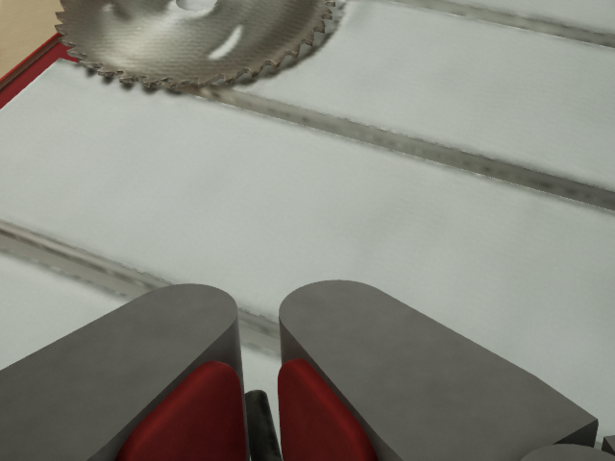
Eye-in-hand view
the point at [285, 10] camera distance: 30.7 centimetres
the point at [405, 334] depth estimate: 11.5 centimetres
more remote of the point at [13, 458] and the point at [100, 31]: The point at [100, 31]
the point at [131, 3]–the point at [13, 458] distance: 25.7 centimetres
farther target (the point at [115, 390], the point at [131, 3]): The point at [131, 3]
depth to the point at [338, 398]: 10.4 centimetres
